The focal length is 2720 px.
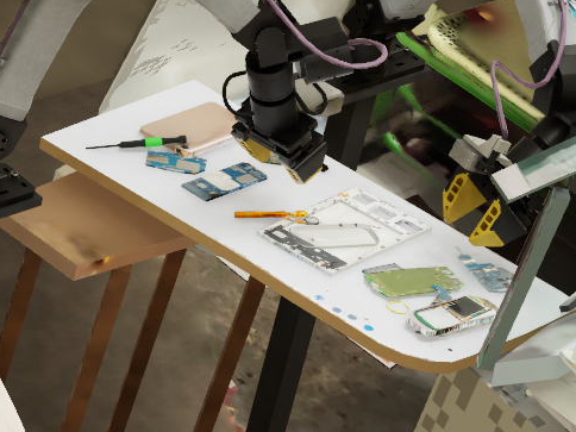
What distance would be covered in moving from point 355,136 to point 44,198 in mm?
542

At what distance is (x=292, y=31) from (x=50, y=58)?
308mm

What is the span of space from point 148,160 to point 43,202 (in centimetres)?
15.0

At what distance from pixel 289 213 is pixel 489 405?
1.239 ft

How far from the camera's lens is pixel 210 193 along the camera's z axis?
137.23 inches

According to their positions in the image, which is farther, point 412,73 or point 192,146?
point 412,73

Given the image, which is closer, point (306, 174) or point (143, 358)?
point (306, 174)

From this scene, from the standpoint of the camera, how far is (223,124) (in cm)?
365.1

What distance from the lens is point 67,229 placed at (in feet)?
11.33

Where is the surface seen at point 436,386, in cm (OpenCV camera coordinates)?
(18.2, 20.9, 334.3)

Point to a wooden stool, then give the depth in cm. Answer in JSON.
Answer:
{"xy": [70, 232], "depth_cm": 344.9}

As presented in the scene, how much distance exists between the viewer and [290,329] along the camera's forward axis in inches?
158.32

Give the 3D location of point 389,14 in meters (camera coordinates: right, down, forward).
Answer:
(0.138, -0.272, 3.675)

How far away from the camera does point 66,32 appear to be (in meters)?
3.20

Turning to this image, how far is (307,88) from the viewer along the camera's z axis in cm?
342.2

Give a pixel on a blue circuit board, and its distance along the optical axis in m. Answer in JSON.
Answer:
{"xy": [242, 173], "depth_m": 3.550}

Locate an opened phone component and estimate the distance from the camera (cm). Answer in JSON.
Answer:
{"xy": [424, 323], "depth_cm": 328.3}

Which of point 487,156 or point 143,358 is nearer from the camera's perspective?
point 487,156

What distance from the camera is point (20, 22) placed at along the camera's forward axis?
3205mm

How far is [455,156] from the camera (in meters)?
3.36
